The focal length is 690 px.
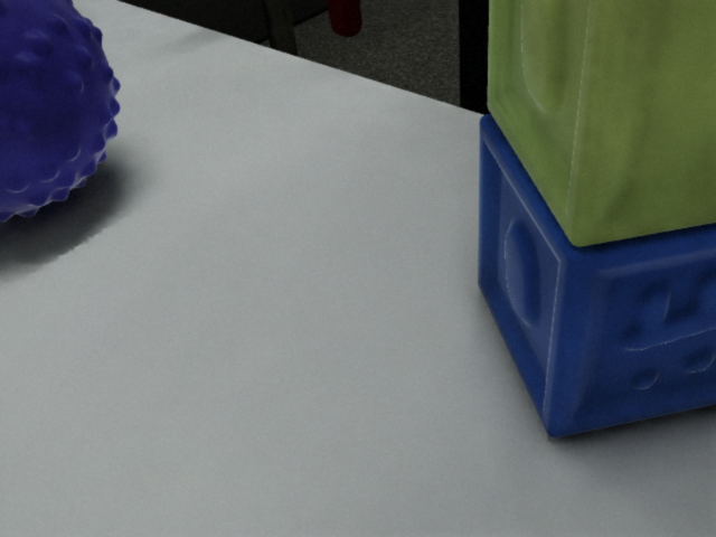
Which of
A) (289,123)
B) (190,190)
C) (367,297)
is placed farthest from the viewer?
(289,123)

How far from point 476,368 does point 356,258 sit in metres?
0.06

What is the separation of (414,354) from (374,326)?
0.050 feet

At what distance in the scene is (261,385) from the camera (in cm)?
17.5

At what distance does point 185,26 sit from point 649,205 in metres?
0.32

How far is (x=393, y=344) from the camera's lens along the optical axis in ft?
0.59

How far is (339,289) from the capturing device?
0.20 m

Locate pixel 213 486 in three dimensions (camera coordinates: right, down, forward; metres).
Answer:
(-0.032, 0.049, 0.154)

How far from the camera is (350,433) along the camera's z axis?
161 mm

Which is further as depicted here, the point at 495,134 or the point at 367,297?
the point at 367,297

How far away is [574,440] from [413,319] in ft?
0.17

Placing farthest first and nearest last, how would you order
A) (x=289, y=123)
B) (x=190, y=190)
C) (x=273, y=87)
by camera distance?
(x=273, y=87), (x=289, y=123), (x=190, y=190)

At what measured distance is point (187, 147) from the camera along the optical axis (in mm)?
273

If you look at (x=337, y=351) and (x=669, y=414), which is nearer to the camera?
(x=669, y=414)

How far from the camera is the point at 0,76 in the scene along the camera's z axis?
0.20m

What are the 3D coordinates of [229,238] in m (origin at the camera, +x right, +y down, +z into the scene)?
(-0.042, -0.010, 0.224)

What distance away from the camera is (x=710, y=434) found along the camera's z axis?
0.492 ft

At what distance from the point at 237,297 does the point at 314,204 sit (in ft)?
0.16

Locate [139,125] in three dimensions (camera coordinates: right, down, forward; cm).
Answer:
(-9.3, -6.0, 29.2)

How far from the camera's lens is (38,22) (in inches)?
8.07

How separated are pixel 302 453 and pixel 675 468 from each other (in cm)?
8.1

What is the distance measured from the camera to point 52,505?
15.5 cm
